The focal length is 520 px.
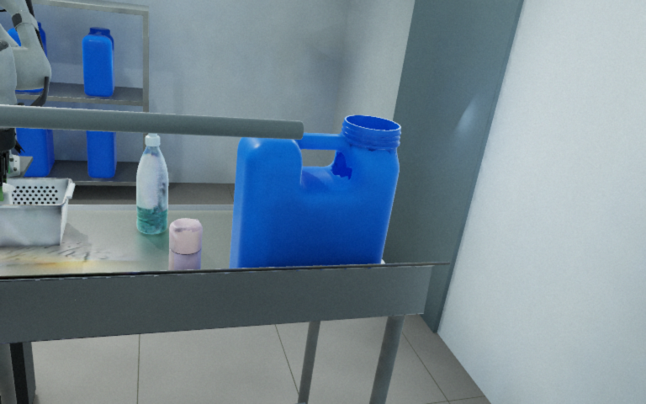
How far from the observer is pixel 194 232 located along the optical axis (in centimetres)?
96.8

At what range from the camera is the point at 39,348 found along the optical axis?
2175 millimetres

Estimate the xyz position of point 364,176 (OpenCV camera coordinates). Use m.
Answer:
(0.082, -0.051, 1.028)

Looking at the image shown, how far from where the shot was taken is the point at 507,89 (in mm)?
2131

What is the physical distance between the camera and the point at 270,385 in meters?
2.157

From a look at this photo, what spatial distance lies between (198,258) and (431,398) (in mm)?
1572

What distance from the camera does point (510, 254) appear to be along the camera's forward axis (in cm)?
210.8

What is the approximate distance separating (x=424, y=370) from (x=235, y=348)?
861 mm

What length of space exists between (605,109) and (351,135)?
1073mm

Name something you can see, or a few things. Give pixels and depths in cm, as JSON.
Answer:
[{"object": "white bottle", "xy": [153, 203], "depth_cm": 130.3}]

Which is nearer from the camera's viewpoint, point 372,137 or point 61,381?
point 372,137

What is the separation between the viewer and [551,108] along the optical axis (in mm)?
1898

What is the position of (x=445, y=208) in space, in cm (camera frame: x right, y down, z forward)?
(59.5, 3.1, 253.2)

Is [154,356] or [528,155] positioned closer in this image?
[528,155]

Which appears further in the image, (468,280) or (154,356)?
(468,280)

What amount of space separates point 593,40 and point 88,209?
5.427 ft

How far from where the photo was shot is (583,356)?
1754 mm

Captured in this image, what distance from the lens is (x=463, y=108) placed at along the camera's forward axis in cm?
239.1
